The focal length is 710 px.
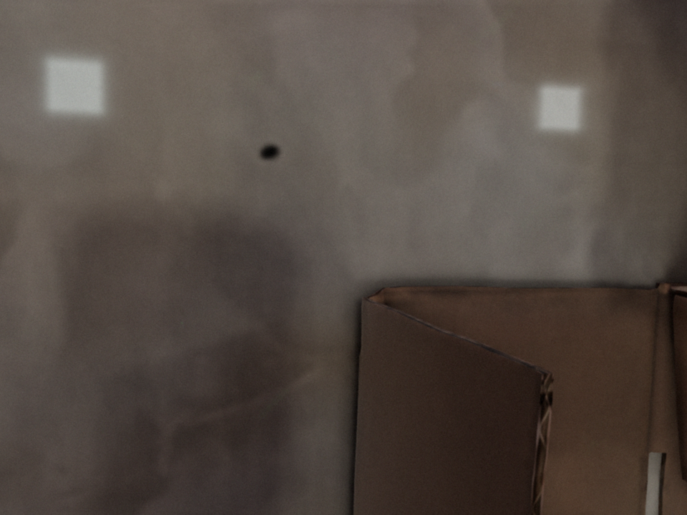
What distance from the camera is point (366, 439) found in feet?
0.39

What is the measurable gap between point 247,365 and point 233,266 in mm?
17

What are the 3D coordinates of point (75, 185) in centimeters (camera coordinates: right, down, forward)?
(-4.2, -1.1, 11.4)

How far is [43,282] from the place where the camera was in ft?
0.37

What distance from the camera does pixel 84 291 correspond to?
4.54 inches

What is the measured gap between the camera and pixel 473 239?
13.4 cm

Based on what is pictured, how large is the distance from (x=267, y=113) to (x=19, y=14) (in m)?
0.04

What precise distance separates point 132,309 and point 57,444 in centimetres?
2.4

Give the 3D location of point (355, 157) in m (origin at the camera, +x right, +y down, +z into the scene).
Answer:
(0.002, -0.018, 0.126)

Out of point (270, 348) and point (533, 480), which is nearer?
point (533, 480)

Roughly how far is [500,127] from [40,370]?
90 millimetres

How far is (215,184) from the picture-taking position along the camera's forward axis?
0.394 feet

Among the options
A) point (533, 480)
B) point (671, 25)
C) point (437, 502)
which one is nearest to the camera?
point (533, 480)

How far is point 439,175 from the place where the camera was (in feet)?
0.43

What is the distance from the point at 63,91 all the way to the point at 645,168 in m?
0.11

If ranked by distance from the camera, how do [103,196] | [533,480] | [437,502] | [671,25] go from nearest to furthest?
[533,480]
[437,502]
[103,196]
[671,25]

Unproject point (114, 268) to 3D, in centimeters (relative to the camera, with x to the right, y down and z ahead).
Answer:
(-3.7, 0.2, 11.6)

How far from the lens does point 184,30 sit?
11.7cm

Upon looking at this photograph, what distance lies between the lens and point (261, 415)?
12.5 cm

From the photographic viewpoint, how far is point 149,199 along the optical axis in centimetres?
11.7

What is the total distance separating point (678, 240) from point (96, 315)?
4.50 inches

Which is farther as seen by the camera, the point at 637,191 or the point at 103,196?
the point at 637,191
